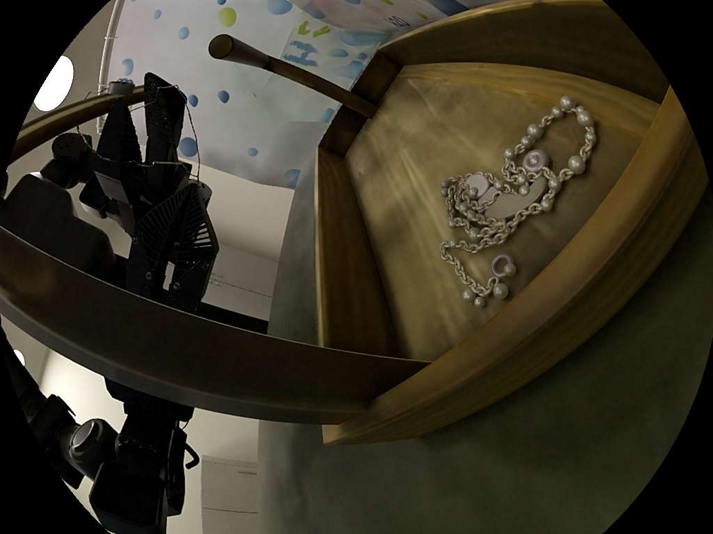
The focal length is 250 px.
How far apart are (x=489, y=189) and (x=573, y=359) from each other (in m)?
0.06

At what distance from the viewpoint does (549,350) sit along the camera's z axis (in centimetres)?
3.6

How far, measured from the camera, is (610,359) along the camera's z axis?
1.40 inches

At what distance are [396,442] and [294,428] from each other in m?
0.13

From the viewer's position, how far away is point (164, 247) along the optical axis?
135 millimetres

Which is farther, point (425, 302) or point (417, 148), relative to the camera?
point (417, 148)

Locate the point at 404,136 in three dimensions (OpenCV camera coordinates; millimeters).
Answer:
(34, -94, 161)

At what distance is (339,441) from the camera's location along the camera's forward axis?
59 mm

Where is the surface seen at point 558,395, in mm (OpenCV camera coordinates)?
(53, 34, 45)

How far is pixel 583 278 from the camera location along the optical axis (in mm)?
23

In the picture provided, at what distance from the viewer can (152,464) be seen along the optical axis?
9.5 cm

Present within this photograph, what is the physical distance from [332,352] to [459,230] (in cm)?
6.8

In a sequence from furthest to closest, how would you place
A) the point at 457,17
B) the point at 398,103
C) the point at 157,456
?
the point at 398,103 > the point at 157,456 > the point at 457,17

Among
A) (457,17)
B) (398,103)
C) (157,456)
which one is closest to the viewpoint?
(457,17)

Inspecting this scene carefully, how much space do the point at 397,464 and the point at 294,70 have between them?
316mm

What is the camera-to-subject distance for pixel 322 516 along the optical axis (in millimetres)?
104

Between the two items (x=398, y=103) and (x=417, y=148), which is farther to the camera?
(x=398, y=103)

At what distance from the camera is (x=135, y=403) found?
0.383ft

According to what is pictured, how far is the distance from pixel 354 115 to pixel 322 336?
0.26m

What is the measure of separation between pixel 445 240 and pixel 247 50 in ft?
0.58

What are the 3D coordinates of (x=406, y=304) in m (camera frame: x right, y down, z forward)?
(0.022, 0.016, 0.108)

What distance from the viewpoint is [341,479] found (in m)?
0.11

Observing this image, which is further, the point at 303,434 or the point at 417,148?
the point at 303,434
